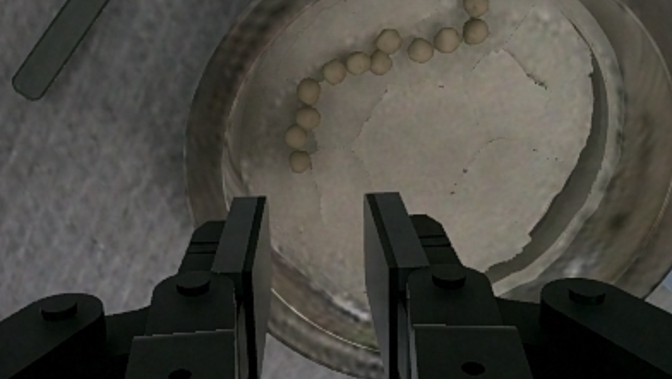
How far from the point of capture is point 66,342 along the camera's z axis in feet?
0.33

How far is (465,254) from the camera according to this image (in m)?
0.23

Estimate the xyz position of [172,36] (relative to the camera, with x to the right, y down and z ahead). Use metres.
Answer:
(-0.047, -0.044, 0.218)

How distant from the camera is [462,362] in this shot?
86mm

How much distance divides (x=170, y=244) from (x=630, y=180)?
5.52 inches

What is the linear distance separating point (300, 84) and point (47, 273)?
11.6cm

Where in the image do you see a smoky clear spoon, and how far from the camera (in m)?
(30, 74), 0.218 m

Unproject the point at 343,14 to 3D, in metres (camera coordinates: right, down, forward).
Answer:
(0.002, -0.045, 0.196)

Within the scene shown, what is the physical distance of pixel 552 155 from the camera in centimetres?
22.0

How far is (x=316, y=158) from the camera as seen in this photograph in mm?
212

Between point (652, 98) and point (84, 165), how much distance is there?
0.16 m

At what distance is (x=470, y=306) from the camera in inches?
4.26

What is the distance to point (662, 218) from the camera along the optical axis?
0.21 m

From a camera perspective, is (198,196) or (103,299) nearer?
(198,196)

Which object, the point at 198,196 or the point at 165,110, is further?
the point at 165,110

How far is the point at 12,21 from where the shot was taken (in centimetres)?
21.4

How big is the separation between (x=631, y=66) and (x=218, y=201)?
11.4 cm

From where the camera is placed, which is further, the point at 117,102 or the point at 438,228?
the point at 117,102
